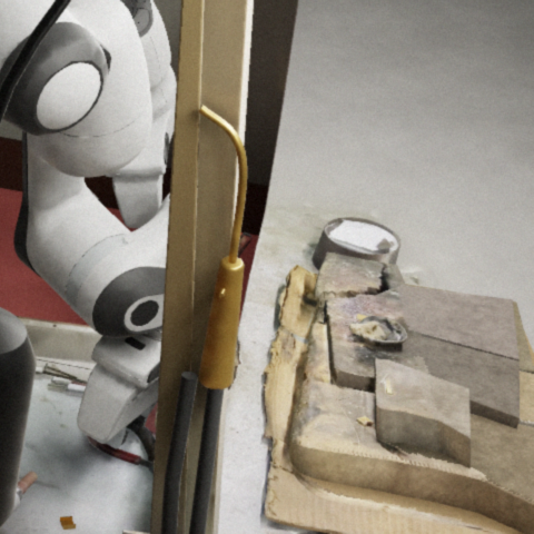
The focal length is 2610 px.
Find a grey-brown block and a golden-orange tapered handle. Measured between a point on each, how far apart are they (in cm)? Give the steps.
Grey-brown block: at (426, 399), depth ≈ 237.7 cm
Golden-orange tapered handle: at (221, 356), depth ≈ 187.2 cm
Gap across the image ≈ 21.6 cm
Depth gap = 237.7 - 187.2 = 50.5 cm
Total distance = √(gap across the image² + depth gap²) = √(21.6² + 50.5²) = 54.9 cm
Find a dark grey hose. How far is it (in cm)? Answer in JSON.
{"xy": [179, 418], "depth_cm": 190.7}
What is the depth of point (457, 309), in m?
2.586
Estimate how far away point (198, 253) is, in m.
1.862
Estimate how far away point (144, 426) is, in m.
2.825
